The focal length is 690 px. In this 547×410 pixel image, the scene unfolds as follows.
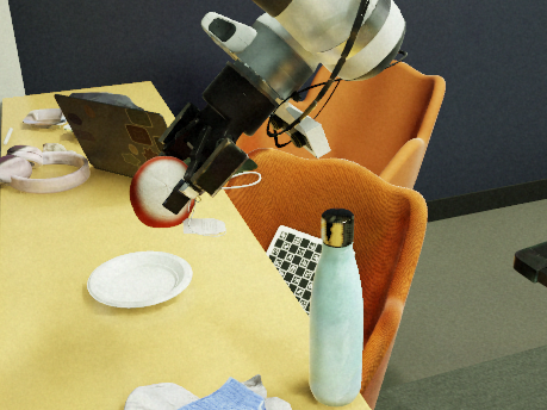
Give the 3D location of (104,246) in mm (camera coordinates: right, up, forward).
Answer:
(-313, -76, 1283)

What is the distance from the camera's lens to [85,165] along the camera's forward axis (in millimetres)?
1541

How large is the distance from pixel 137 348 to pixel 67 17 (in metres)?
1.41

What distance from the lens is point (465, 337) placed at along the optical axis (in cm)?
220.6

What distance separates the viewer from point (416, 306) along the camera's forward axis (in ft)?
7.75

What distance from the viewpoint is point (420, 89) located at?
81.25 inches

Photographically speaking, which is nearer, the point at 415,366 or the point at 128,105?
the point at 128,105

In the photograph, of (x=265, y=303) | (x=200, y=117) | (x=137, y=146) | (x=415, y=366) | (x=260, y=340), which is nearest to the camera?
(x=200, y=117)

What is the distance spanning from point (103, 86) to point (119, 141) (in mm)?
832

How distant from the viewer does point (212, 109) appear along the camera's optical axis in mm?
794

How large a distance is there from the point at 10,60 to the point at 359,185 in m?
1.25

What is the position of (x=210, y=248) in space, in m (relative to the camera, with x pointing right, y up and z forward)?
(-0.115, -0.079, 1.265)

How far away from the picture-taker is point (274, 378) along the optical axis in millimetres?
944

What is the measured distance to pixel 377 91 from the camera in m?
2.18

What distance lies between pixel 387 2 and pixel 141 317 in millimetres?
635

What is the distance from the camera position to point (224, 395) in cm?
85.3

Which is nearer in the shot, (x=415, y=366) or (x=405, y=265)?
(x=405, y=265)

